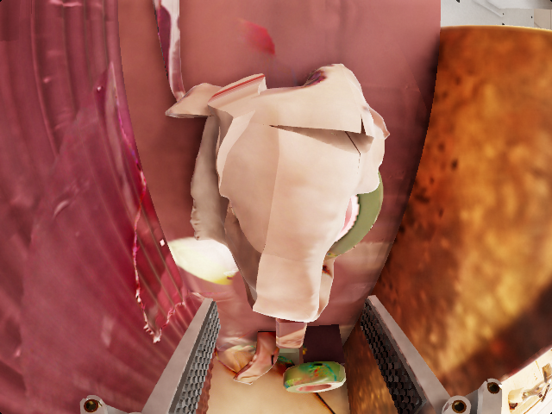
How far is the beige rag @ column 301, row 217 from where the picture was taken? Answer: Around 4.0 in.
Please compare the green tape roll @ column 314, row 371 and the thin flat strip @ column 171, row 48 and say which is nearer to the camera. Answer: The thin flat strip.
Camera-to-spot at column 69, row 148 range? Answer: Around 3.8 in.
For this image, is the camera closer to the spot at column 82, row 116 or not, when compared with the spot at column 132, row 204? Answer: Yes.
Could you check which is nearer to the camera, the spot at column 97, row 132 or the spot at column 72, row 372? Answer: The spot at column 72, row 372.
How far off is the thin flat strip @ column 171, row 48 from the green tape roll @ column 314, row 371? Answer: Around 14.1 in.
What's the range from the camera to the spot at column 133, row 399? Answer: Around 4.8 in.
